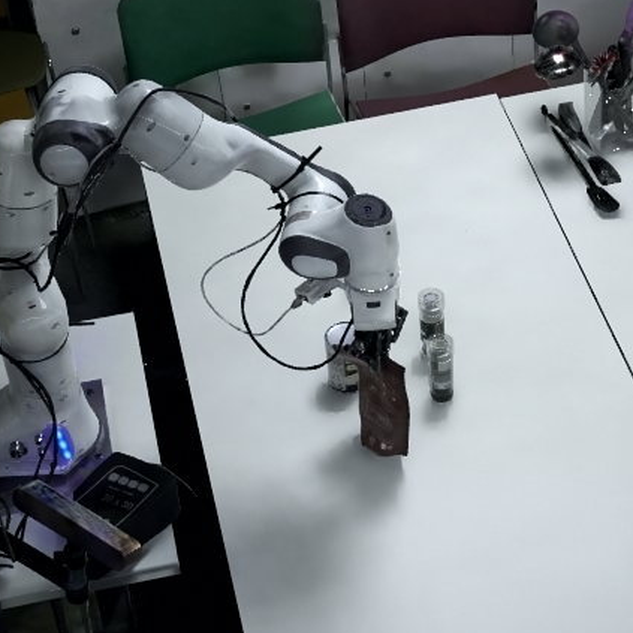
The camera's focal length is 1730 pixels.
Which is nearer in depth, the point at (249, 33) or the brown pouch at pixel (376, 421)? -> The brown pouch at pixel (376, 421)
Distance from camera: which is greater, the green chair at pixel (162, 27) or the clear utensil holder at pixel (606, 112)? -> The green chair
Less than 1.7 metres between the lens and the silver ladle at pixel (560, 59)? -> No
